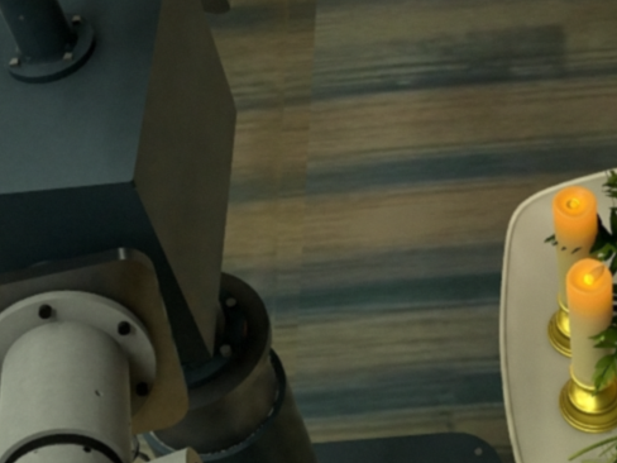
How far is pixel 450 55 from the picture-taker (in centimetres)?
275.4

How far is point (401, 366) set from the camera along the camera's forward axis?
2293 mm

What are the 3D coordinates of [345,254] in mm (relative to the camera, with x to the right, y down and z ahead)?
(70, 44, 2471)

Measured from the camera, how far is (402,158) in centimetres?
259.6

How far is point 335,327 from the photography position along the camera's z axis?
2.372m

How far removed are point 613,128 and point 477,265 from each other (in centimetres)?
41.6

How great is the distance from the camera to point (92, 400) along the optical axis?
2.693 feet

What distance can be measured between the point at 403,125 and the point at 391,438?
2.942 ft

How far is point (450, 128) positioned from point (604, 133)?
0.307 m

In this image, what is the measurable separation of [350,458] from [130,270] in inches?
42.73

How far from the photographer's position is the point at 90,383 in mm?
834

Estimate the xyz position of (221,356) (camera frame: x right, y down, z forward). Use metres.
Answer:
(-0.079, 0.115, 1.235)

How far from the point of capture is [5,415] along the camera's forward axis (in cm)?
82.6

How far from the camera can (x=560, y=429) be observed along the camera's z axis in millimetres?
1302

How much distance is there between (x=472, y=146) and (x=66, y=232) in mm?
1730

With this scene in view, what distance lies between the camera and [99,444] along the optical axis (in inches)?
31.62

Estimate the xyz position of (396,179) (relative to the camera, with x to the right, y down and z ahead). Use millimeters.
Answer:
(171, -102, 2566)
